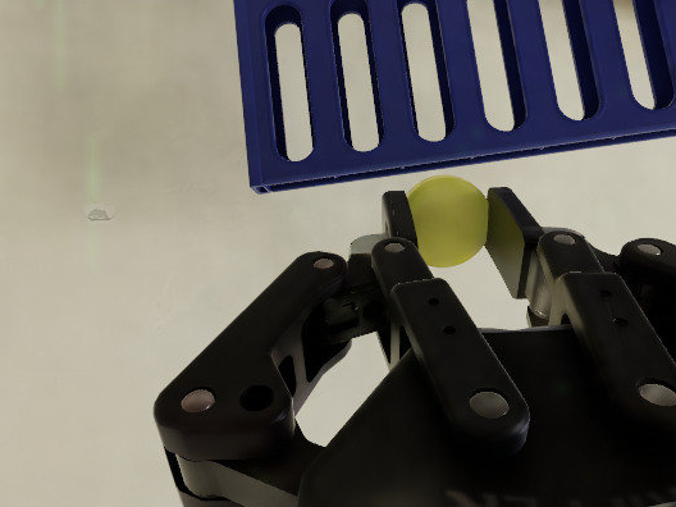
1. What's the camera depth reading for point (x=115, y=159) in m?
Roughly 0.345 meters
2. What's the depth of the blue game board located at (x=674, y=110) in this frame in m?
Roughly 0.220 meters
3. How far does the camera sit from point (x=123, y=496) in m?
Roughly 0.310 meters
